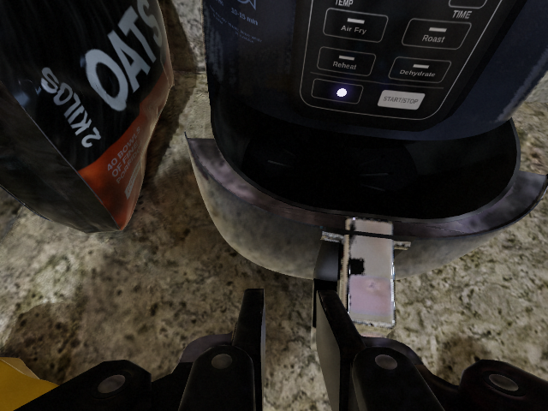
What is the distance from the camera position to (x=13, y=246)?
0.322 metres

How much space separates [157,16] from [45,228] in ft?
0.901

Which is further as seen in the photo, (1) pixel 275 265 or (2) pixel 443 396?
(1) pixel 275 265

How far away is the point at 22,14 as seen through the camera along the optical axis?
196mm

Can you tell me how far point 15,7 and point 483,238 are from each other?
1.095 feet

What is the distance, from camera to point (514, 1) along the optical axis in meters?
0.125

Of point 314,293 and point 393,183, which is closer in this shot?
point 314,293

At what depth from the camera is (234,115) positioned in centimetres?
27.4

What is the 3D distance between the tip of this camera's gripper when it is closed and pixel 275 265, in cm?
14.0

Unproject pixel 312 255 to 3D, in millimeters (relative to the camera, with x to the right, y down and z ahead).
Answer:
(26, 34, 192)

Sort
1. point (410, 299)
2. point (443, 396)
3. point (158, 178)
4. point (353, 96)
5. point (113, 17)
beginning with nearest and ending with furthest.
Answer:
point (443, 396)
point (353, 96)
point (113, 17)
point (410, 299)
point (158, 178)

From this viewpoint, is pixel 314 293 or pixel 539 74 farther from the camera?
pixel 314 293

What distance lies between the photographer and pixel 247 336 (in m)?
0.068

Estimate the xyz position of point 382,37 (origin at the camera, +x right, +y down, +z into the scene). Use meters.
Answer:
(0.052, -0.081, 0.138)

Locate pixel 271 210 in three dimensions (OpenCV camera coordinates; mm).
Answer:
(-2, 3, 167)

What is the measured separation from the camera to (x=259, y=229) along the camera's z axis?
0.183m

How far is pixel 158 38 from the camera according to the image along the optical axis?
319 millimetres

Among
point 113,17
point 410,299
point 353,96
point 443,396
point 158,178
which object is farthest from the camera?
point 158,178

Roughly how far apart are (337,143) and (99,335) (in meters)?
0.327

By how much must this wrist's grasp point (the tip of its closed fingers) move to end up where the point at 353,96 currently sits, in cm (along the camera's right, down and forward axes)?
(3.9, -10.1, 6.2)

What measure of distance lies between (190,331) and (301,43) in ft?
0.879

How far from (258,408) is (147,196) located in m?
0.336

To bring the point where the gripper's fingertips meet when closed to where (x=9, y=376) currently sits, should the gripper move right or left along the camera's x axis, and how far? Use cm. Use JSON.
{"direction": "left", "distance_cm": 18.4}

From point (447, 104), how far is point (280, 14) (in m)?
0.104

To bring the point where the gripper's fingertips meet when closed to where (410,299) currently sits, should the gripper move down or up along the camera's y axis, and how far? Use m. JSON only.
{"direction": "down", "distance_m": 0.061}

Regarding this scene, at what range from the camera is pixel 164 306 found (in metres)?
0.294

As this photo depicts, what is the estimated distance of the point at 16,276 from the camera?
306mm
